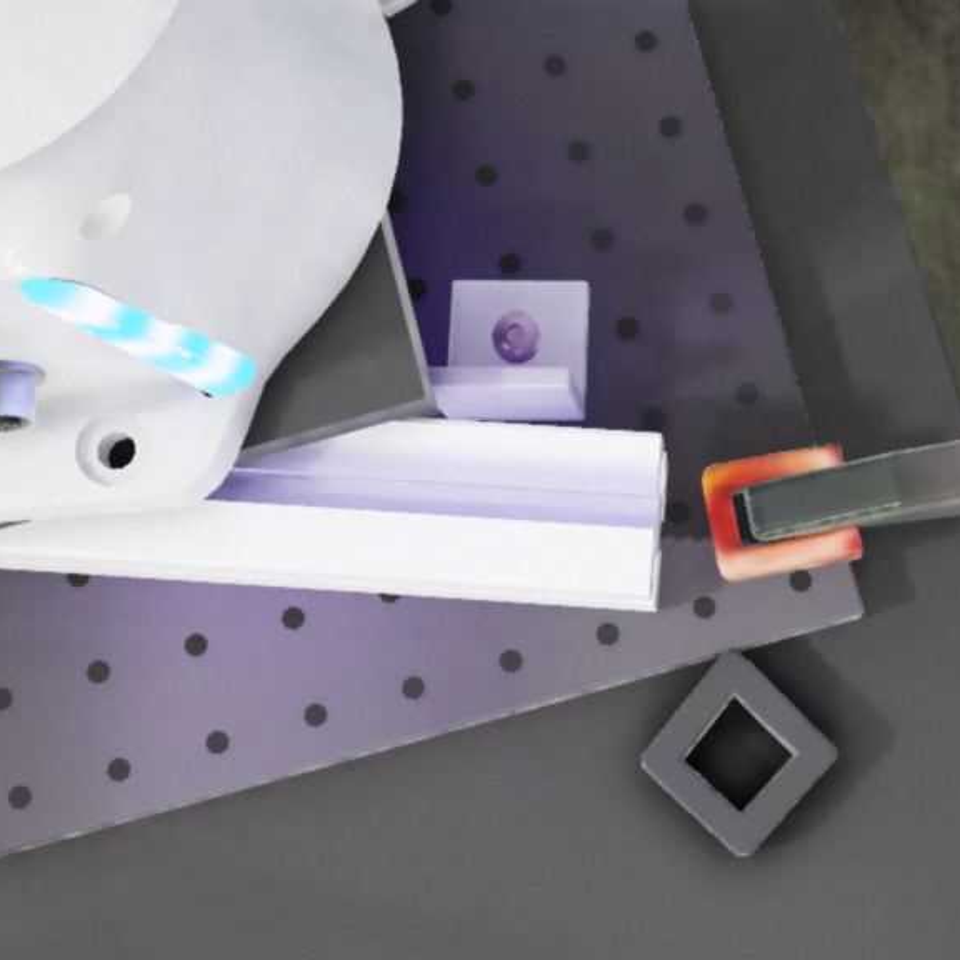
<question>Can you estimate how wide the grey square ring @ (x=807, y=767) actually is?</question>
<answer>My estimate is 0.036 m.</answer>
